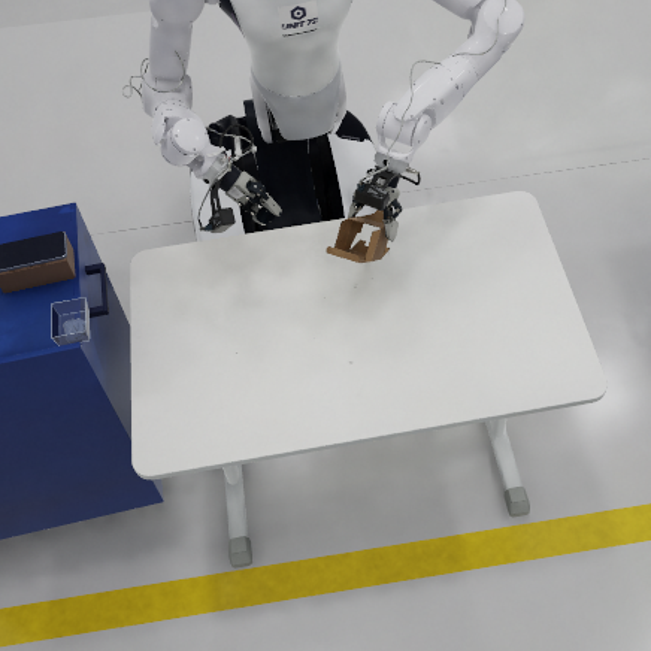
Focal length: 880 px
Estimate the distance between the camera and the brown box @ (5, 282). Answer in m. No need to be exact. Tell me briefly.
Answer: It's 1.9 metres away.
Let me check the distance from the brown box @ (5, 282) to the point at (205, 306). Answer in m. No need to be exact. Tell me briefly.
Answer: 0.4 metres or so.
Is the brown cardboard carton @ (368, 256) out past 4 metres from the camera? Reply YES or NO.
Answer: NO
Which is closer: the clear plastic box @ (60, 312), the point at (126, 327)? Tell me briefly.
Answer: The clear plastic box @ (60, 312) is in front.
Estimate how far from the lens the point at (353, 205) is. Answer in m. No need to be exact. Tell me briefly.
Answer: 1.9 metres.
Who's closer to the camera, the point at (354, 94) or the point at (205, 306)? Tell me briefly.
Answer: The point at (205, 306), I think.
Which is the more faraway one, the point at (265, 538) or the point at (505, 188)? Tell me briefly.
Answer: The point at (505, 188) is farther.
